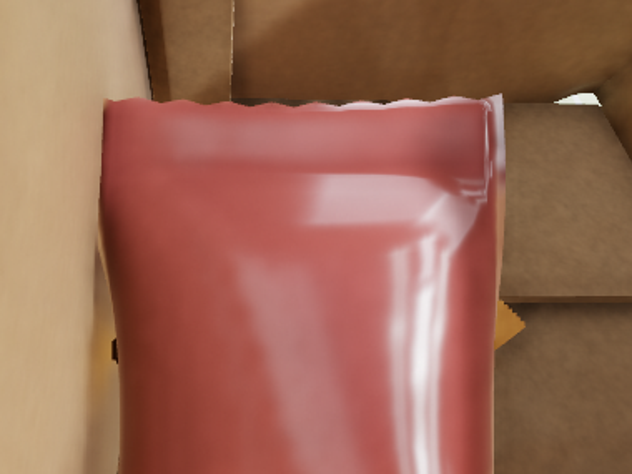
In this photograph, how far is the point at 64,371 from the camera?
0.073 m

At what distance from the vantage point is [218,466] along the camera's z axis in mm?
73

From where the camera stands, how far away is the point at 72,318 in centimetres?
7.8

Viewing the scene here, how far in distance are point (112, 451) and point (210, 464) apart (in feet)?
0.172

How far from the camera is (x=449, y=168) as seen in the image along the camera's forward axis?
0.106m

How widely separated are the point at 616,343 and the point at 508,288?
3.4cm

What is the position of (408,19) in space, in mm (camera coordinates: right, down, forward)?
(27, -67, 171)

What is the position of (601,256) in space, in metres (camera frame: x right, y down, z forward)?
(0.084, 0.006, 0.171)

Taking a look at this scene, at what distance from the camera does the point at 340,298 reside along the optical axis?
8.2cm

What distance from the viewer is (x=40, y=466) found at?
0.204ft

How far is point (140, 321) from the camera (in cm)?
8.4

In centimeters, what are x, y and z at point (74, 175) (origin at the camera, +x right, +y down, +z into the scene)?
(-3.8, -1.0, 8.0)

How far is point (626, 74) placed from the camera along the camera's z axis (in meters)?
0.202

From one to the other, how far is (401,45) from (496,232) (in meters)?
0.099

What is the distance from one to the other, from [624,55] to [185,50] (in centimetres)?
14.8

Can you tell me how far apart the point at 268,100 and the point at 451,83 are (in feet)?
0.214

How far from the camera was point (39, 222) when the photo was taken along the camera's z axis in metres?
0.062
